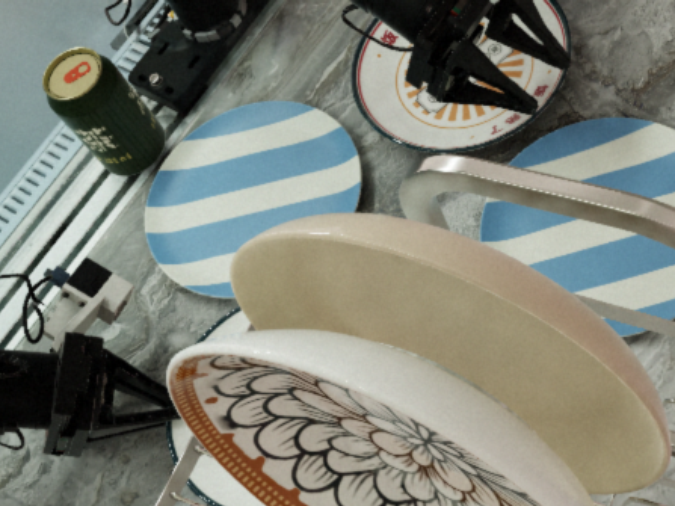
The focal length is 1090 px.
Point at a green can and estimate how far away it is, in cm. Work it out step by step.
Pixel: (103, 92)
Edges: (55, 56), (152, 164)
Span in the image = sqrt((152 - 55)^2 + (164 - 56)^2) = 145 px
True span ≈ 12.4 cm
Depth = focal length * true span / span in the image = 1090 * 12.4 / 145 = 93.2 cm
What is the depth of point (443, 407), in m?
0.34
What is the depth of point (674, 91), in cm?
92.2
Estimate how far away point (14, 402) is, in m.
0.80
